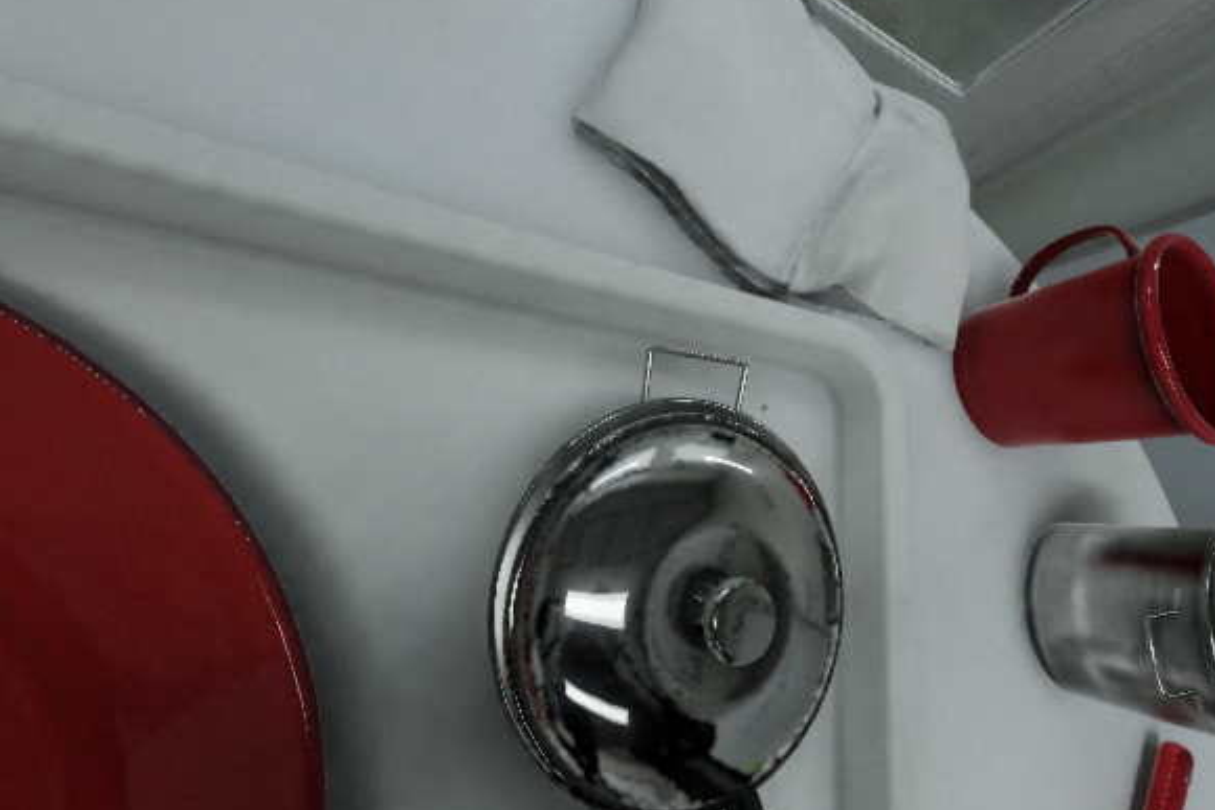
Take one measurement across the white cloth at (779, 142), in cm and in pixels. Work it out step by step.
Actual size ≈ 21.2 cm
Edge pixels: (637, 8), (961, 313)
Size in pixels = √((961 - 637)² + (313 - 8)²) = 445 px
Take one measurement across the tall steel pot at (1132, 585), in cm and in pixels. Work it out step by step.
Actual size ≈ 8.5 cm
Edge pixels: (1155, 527), (1155, 720)
Size in pixels = 720 - 527 = 193 px
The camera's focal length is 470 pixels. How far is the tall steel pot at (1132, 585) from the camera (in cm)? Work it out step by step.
Depth = focal length · actual size / size in pixels = 470 · 8.5 / 193 = 20.7 cm
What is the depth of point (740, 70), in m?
0.20
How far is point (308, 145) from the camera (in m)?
0.14
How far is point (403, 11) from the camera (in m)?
0.16
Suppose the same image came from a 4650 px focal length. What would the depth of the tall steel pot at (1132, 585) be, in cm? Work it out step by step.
Depth = focal length · actual size / size in pixels = 4650 · 8.5 / 193 = 204.8 cm
